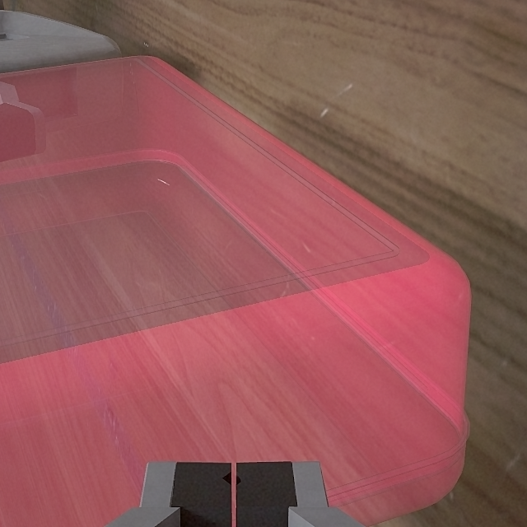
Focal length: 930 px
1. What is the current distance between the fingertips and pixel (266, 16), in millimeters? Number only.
283
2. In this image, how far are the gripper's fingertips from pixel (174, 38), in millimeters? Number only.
376
